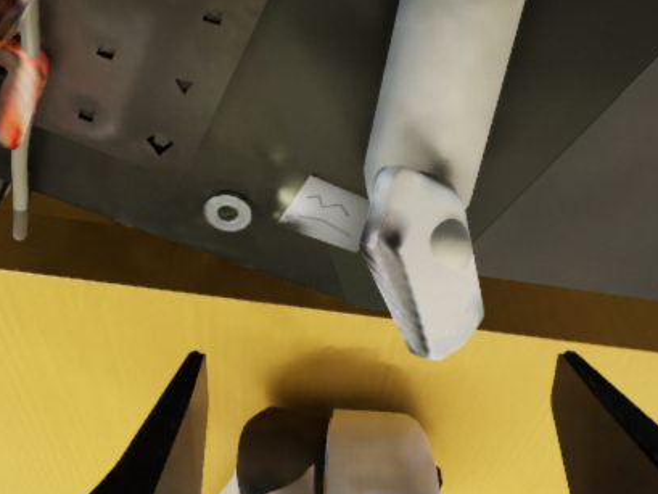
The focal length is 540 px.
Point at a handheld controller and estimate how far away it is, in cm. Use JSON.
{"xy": [425, 195], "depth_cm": 15.3}
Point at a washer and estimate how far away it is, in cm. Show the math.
Position in the image: (217, 201)
Edges: (203, 212), (252, 212)
Apparent size = 252 - 203 = 49 px
Actual size ≈ 2.0 cm
Depth = focal length · actual size / apparent size = 540 · 2.0 / 49 = 22.0 cm
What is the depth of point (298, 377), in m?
0.303
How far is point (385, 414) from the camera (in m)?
0.306
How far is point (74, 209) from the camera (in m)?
0.373
